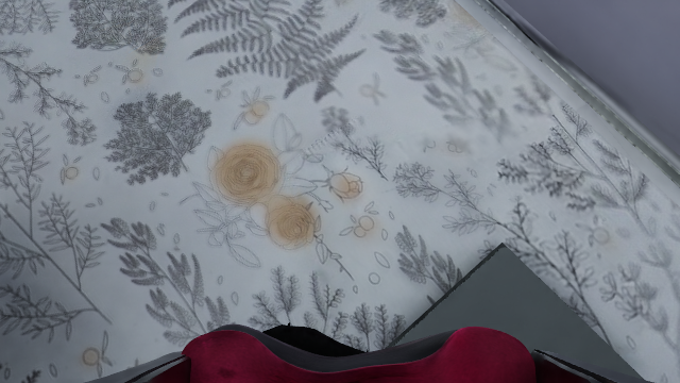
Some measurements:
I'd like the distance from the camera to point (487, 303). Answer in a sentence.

Point (487, 303) is at a depth of 32.9cm.

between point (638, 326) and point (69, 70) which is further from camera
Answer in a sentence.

Between point (69, 70) and point (638, 326), the one that lies farther from the camera is point (69, 70).

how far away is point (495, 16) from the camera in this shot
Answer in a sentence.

Seen from the camera, point (495, 16) lies at a depth of 46.1cm.

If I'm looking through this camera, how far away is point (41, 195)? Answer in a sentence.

The camera sees point (41, 195) at a depth of 37.0cm.

